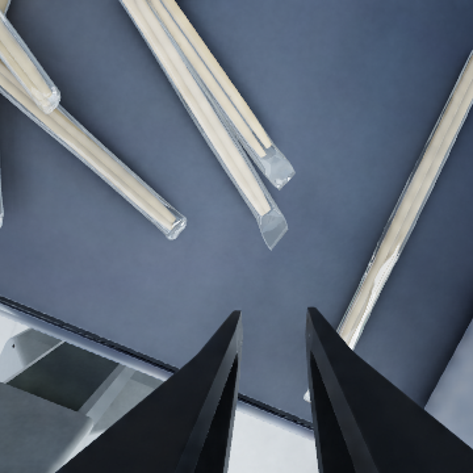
To point the jaws dead-on at the surface at x=83, y=220, how much should they move horizontally and vertically in the tool frame?
A. 11.3 centimetres left, then 0.8 centimetres up
B. 11.3 centimetres right, then 0.8 centimetres up
Answer: A
Is the surface at x=339, y=133 located at the right of the gripper, in this picture?
A. No
B. Yes
Answer: B
For a student exercise: find the displacement, in the gripper frame, from the fingertips to the surface at x=273, y=139.
A. 0.0 centimetres left, then 4.9 centimetres up, then 9.7 centimetres forward
B. 0.0 centimetres left, then 4.9 centimetres down, then 9.7 centimetres forward
Answer: A
Moving forward 5.6 centimetres along where it's aimed, does the hand stay short of the surface at x=83, y=220?
A. Yes
B. No
Answer: A
How much further along its pointing direction must the tool tip go to reach the level of the surface at x=339, y=133?
A. 5.2 centimetres
B. 10.0 centimetres
Answer: B
